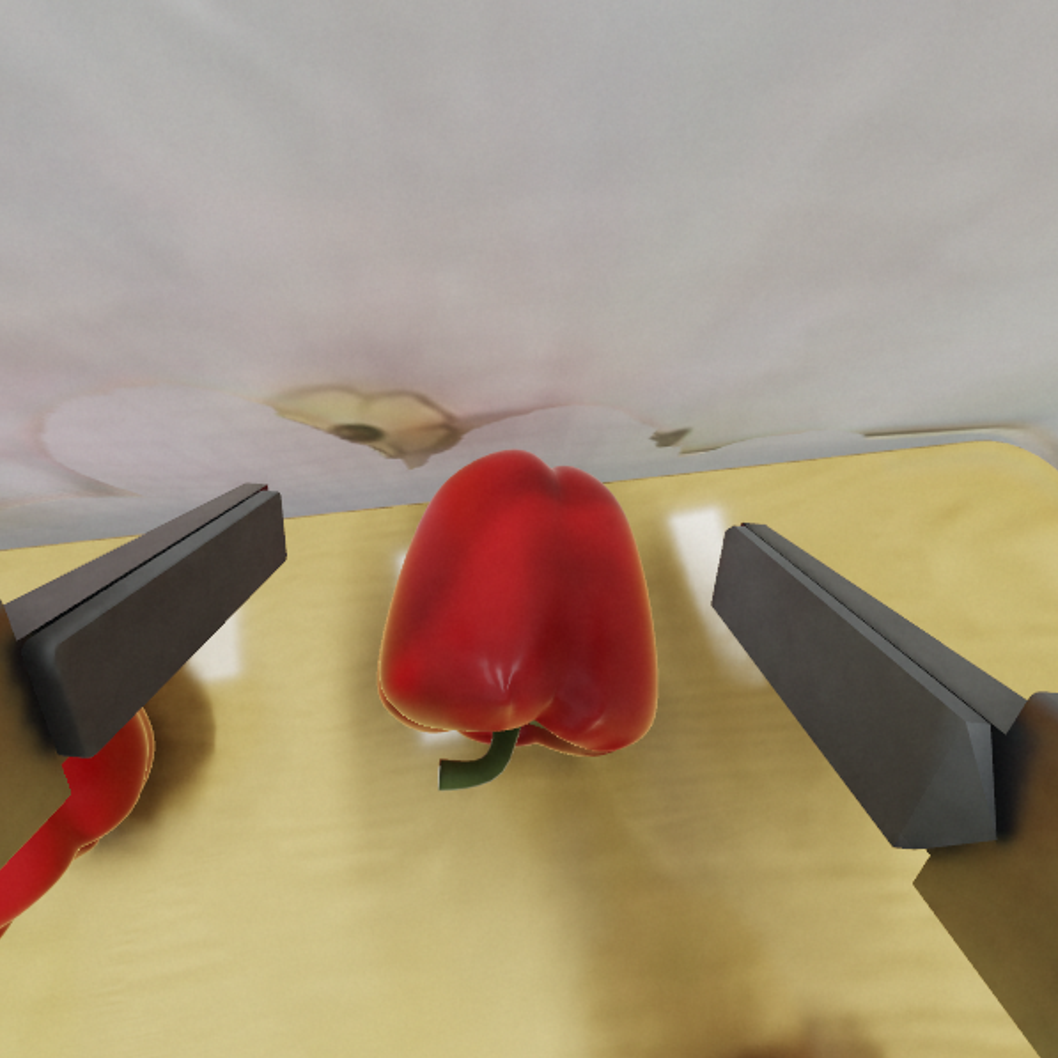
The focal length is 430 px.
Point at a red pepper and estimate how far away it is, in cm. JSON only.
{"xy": [536, 624], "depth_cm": 8.6}
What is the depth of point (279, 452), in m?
0.138
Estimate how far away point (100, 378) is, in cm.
9.7
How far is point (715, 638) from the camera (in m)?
0.158
